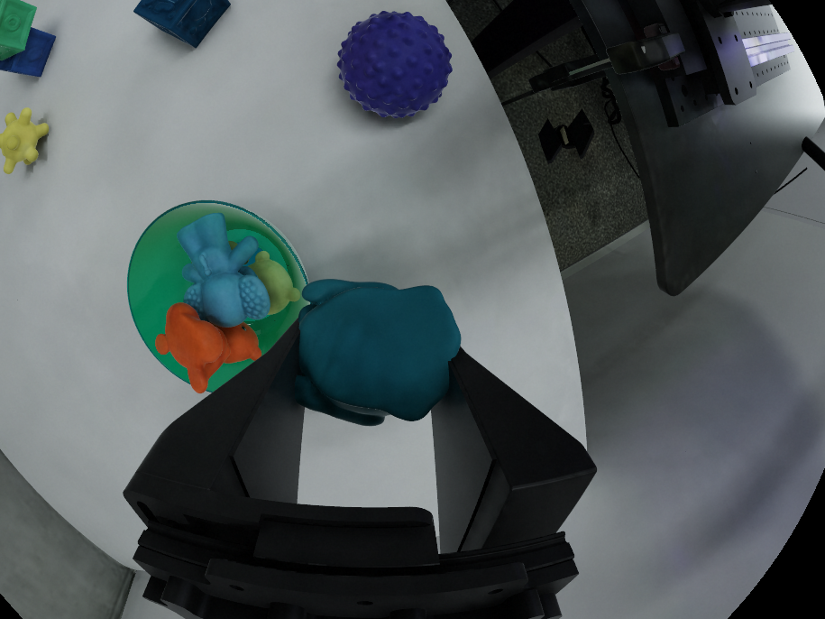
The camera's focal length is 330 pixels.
Question: How far left or right of the fingertips is the purple ball near [414, 53]? I need it in m. A rough figure will do.
Answer: 0.03 m to the right

Question: Say the move that gets the fingers lined up with the dark blue cube near [175, 7]. I need it in m. A rough figure will do.
Answer: 0.16 m to the left / 0.21 m up

Question: What distance along the pointing axis separates the jaws from the purple ball near [414, 53]? I need it in m. A rough figure will do.
Answer: 0.10 m

